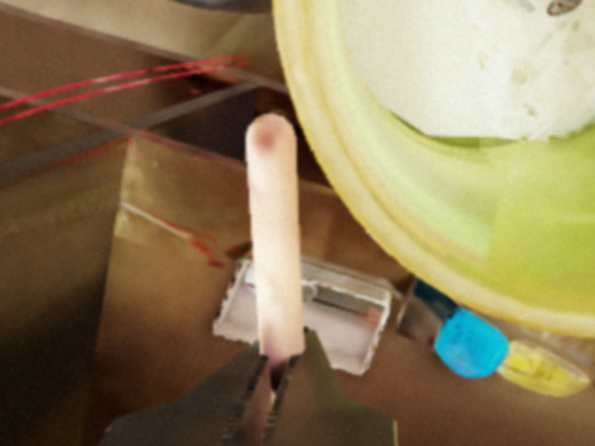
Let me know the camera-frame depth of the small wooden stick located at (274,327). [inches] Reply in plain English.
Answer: In camera coordinates, the small wooden stick located at (274,327) has a depth of 3.2 inches.
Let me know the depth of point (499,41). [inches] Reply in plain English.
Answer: In camera coordinates, point (499,41) has a depth of 18.3 inches.
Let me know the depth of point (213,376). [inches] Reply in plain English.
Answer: In camera coordinates, point (213,376) has a depth of 3.1 inches.
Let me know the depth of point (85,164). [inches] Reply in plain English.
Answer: In camera coordinates, point (85,164) has a depth of 18.2 inches.
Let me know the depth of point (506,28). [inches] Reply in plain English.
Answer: In camera coordinates, point (506,28) has a depth of 18.2 inches.
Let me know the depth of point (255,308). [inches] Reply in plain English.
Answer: In camera coordinates, point (255,308) has a depth of 21.1 inches.
